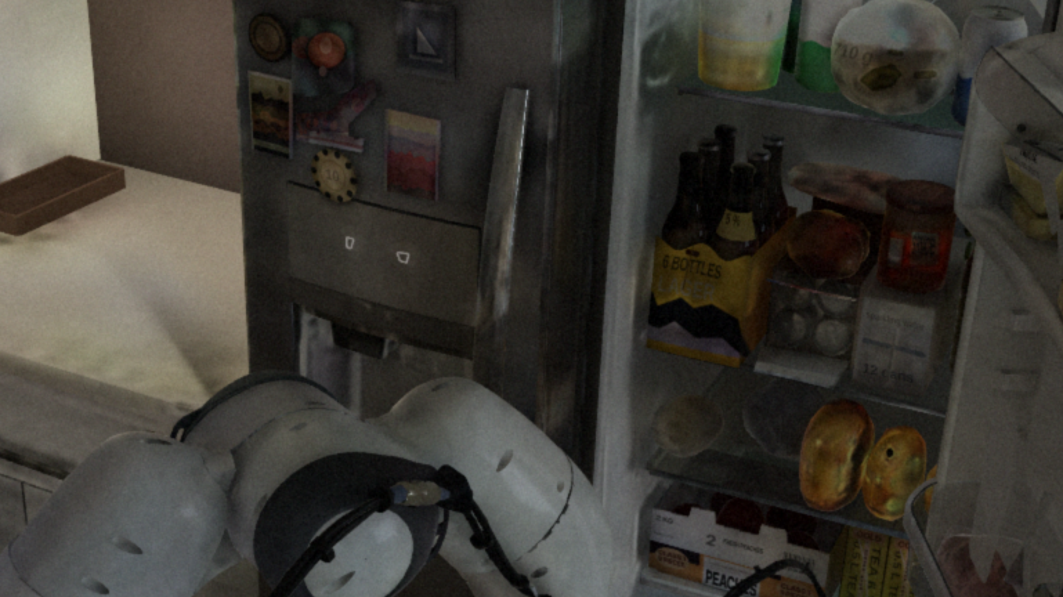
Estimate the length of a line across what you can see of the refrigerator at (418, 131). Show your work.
Real span ≈ 41.6 cm
Edge pixels: (237, 131), (599, 131)
Span in the image = 599 - 237 = 362 px
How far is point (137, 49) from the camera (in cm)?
272.2
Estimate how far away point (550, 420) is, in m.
1.769
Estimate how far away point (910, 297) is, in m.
1.809
